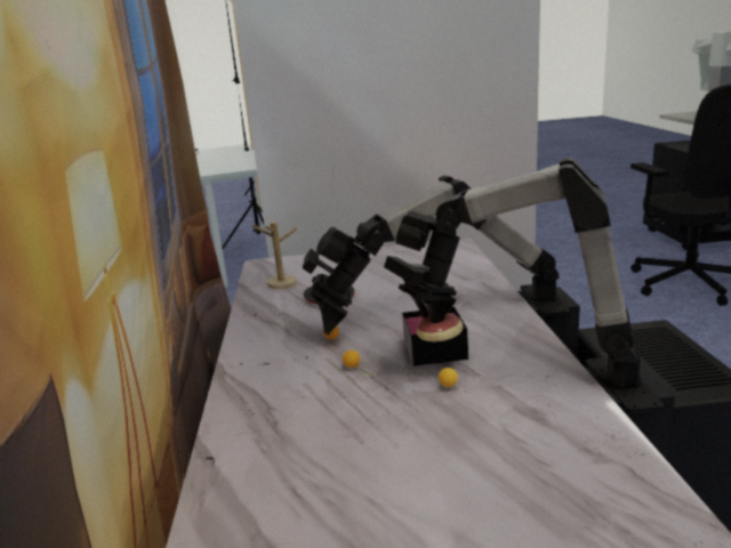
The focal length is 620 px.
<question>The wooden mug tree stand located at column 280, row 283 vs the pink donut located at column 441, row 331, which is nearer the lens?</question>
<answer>The pink donut.</answer>
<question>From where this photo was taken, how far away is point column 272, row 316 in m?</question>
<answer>~1.68 meters.</answer>
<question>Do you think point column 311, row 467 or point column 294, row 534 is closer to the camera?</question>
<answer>Point column 294, row 534.</answer>
